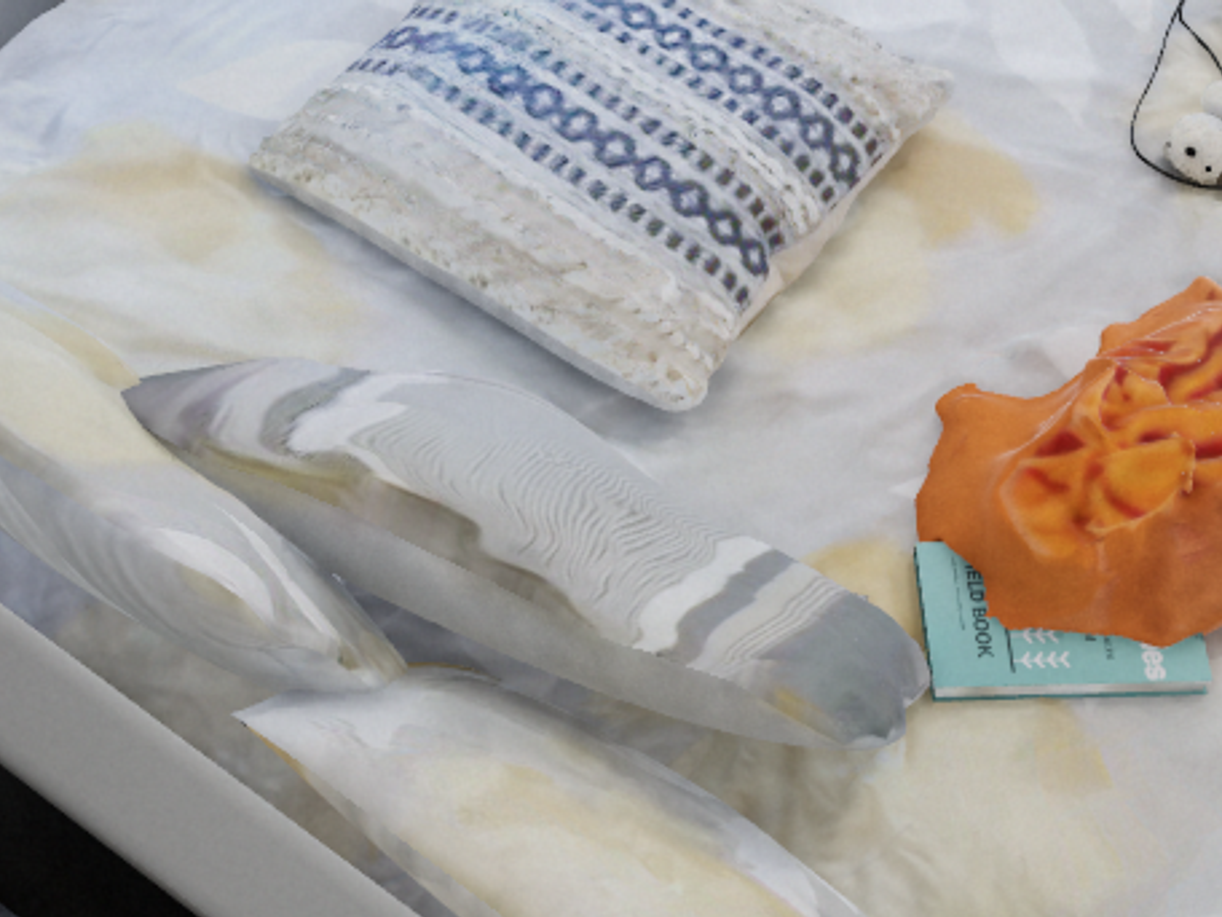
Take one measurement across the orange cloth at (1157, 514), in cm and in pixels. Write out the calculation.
Real size ≈ 26.3 cm
Endpoints: (1088, 361), (1211, 631)
Size in the image = √((1211 - 1088)² + (631 - 361)²) = 297 px
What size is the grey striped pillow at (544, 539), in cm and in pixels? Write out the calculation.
Real size ≈ 62.2 cm
Endpoints: (199, 367), (905, 720)
Size in the image = √((905 - 199)² + (720 - 367)²) = 789 px
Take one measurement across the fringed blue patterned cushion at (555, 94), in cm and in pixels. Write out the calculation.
Real size ≈ 46.1 cm
Endpoints: (410, 8), (819, 253)
Size in the image = √((819 - 410)² + (253 - 8)²) = 477 px
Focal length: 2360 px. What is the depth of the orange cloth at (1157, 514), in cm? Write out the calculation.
Depth = focal length · real size / size in the image = 2360 · 26.3 / 297 = 209.0 cm
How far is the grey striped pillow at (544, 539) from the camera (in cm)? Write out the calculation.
Depth = focal length · real size / size in the image = 2360 · 62.2 / 789 = 186.0 cm
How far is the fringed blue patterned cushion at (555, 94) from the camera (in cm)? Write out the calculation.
Depth = focal length · real size / size in the image = 2360 · 46.1 / 477 = 228.1 cm
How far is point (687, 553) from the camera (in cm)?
188.3
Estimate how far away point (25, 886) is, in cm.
251.5
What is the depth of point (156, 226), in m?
2.223
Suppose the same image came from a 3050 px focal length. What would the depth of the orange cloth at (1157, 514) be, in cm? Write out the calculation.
Depth = focal length · real size / size in the image = 3050 · 26.3 / 297 = 270.1 cm
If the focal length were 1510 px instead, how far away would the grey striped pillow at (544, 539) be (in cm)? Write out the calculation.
Depth = focal length · real size / size in the image = 1510 · 62.2 / 789 = 119.0 cm
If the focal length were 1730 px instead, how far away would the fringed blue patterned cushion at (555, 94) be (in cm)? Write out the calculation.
Depth = focal length · real size / size in the image = 1730 · 46.1 / 477 = 167.2 cm
